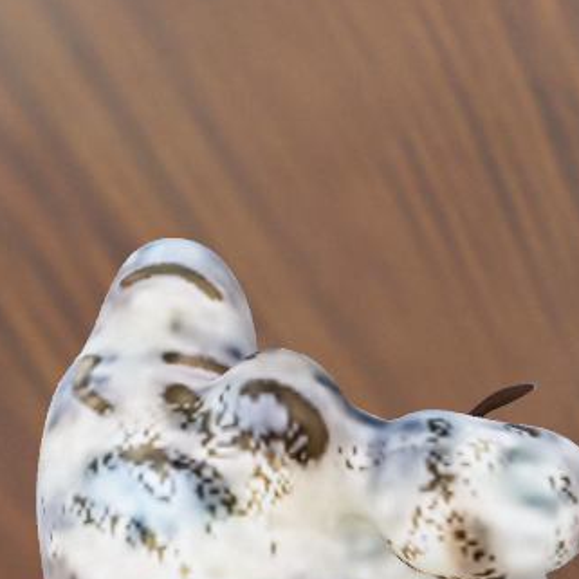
Give me the depth of the spotted white toy at pixel column 174, row 486. (Unit: cm) Just the number.
Answer: 8.1
Give me the depth of the spot at column 105, row 462. (Unit: cm) Just the number.
Answer: 8.3
Give me the depth of the spot at column 195, row 183. (Unit: cm) Just the number.
Answer: 17.4
Give me the depth of the spot at column 82, row 174. (Unit: cm) Just the number.
Answer: 17.2
Give me the depth of the spot at column 80, row 574. (Unit: cm) Just the number.
Answer: 8.2
Give me the depth of the spot at column 323, row 20. (Unit: cm) Just the number.
Answer: 16.4
How far is the spotted white toy at pixel column 174, row 486 from the spot at column 323, row 20 (cm)? Just the number.
Answer: 10.3
What distance separates the spot at column 514, row 498 from the camera (cm)? Just the number.
Answer: 8.3
